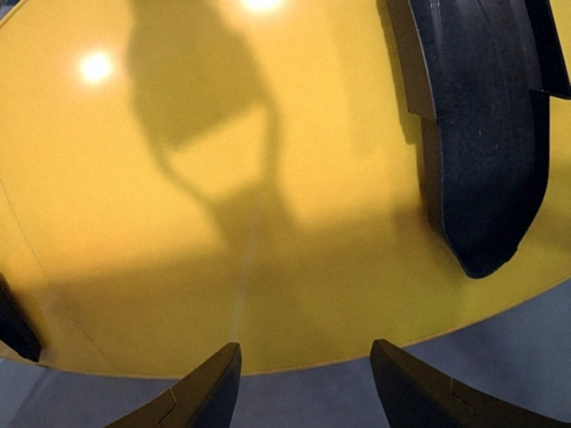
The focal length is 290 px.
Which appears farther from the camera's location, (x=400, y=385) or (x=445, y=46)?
(x=445, y=46)

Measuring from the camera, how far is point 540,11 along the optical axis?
0.120 metres

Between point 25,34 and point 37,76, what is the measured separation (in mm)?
53

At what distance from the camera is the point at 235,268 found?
25.2cm

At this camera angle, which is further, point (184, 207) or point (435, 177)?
point (184, 207)

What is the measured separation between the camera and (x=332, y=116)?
0.198m

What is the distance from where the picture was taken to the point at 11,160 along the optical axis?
0.687 ft

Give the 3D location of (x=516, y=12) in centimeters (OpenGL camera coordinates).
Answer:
(18.8, 16.5, -14.0)

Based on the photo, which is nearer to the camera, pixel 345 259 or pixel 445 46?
pixel 445 46

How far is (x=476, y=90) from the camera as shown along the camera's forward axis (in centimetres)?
17.7

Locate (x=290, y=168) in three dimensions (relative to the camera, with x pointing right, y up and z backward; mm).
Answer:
(4, 34, -215)

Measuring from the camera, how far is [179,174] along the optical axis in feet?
0.714

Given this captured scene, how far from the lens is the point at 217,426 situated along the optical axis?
0.207ft

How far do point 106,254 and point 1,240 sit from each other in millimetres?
201

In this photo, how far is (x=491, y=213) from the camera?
0.725 ft

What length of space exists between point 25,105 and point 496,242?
490 millimetres

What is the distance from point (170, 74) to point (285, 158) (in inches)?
4.29
